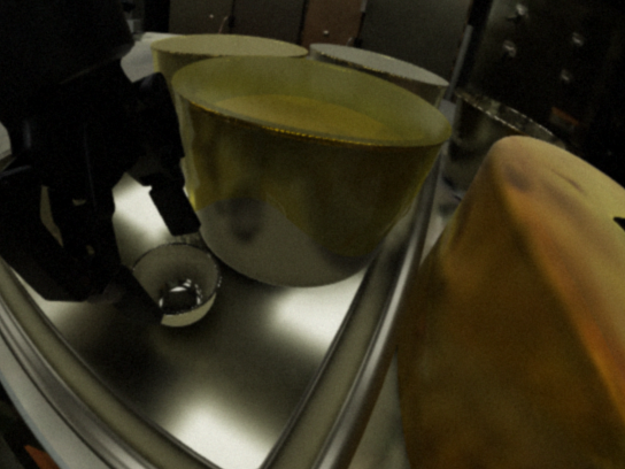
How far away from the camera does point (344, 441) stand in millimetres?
109

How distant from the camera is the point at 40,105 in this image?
80 mm

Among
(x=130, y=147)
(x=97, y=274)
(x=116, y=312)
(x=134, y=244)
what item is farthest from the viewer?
(x=134, y=244)

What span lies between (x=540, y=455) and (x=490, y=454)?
1.06 inches

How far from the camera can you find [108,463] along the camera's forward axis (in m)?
0.079

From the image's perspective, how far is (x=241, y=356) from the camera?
0.181 metres

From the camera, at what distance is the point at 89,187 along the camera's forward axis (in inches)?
4.03

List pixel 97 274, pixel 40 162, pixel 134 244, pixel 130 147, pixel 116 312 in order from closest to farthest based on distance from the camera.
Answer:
pixel 40 162, pixel 97 274, pixel 130 147, pixel 116 312, pixel 134 244

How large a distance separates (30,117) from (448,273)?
21.2cm

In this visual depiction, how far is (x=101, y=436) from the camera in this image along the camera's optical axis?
0.281 feet

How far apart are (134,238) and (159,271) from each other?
6.0cm

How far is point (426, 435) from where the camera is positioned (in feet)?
0.450

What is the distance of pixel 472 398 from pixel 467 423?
0.50 inches

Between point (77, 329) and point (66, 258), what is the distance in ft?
0.373

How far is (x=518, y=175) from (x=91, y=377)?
0.274m

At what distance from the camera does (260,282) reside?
0.750 feet

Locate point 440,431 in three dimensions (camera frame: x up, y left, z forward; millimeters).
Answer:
(-98, -65, 128)

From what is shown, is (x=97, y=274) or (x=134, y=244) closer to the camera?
(x=97, y=274)

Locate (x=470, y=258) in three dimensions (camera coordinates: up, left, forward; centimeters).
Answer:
(-1.2, -8.1, 14.8)

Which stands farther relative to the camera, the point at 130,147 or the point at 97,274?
the point at 130,147

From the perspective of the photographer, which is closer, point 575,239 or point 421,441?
point 575,239

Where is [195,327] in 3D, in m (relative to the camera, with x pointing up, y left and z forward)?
(-0.061, 0.075, 0.189)

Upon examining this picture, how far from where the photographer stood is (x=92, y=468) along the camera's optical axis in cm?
10.6
